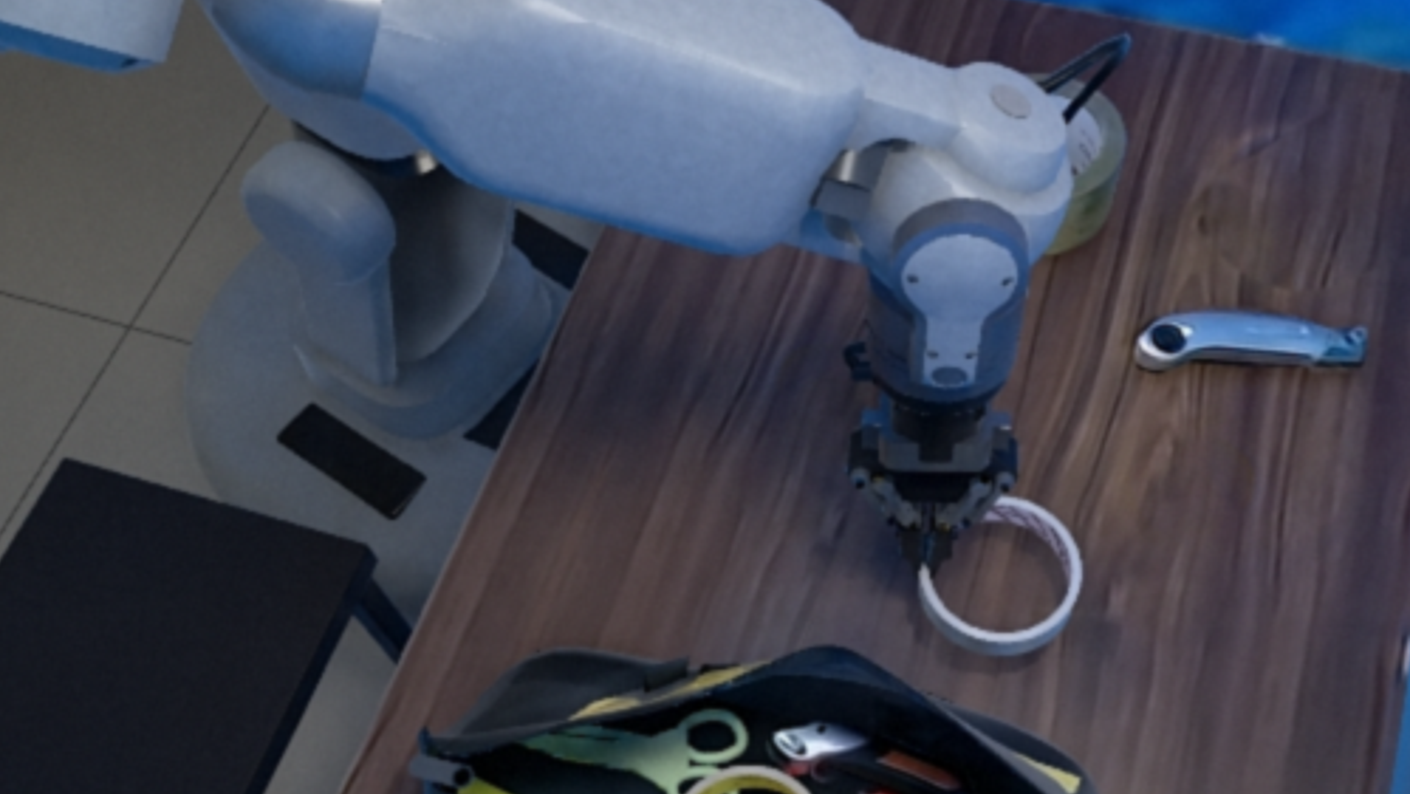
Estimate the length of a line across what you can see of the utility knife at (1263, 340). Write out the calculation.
Real span ≈ 15.6 cm
Endpoints: (1135, 340), (1366, 340)
Span in the image = 1366 - 1135 = 231 px
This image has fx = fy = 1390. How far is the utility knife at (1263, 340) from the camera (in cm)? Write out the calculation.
Depth = focal length · real span / span in the image = 1390 · 15.6 / 231 = 93.9 cm
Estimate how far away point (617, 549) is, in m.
0.912
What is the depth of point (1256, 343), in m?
0.942
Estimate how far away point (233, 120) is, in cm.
208.5
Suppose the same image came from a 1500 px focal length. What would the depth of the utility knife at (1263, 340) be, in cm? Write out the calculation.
Depth = focal length · real span / span in the image = 1500 · 15.6 / 231 = 101.3 cm
